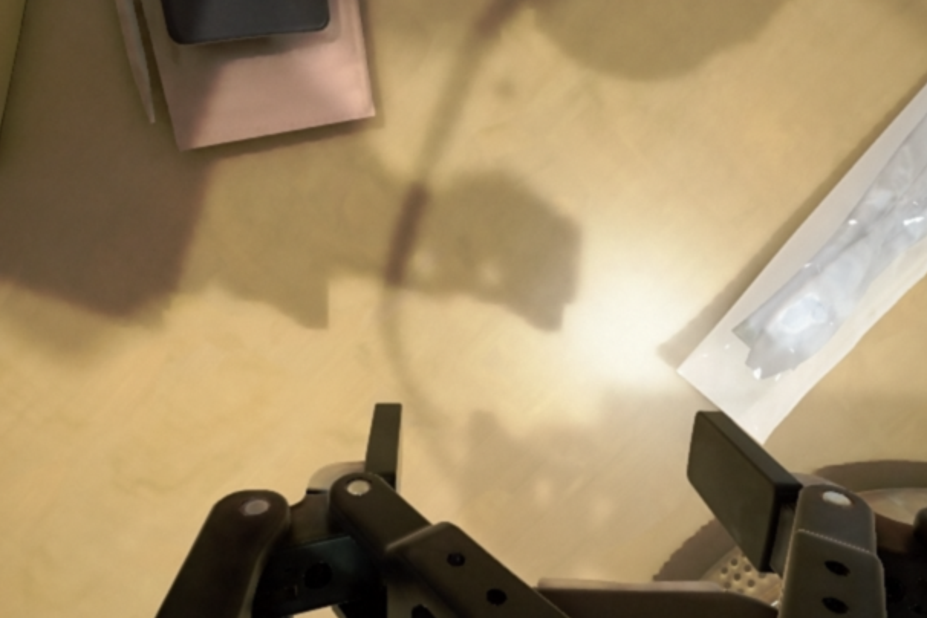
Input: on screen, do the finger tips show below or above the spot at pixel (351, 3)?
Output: Below
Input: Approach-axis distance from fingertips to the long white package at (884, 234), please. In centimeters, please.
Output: ~3.8 centimeters
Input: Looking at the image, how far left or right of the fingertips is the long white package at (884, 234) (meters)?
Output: Right 0.123 meters
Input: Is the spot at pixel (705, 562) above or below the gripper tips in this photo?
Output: Below
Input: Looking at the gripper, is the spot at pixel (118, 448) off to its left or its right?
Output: Left
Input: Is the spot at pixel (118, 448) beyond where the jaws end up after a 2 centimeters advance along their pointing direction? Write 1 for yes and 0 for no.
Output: 1
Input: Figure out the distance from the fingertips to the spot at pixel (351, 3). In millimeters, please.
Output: ~146 millimeters
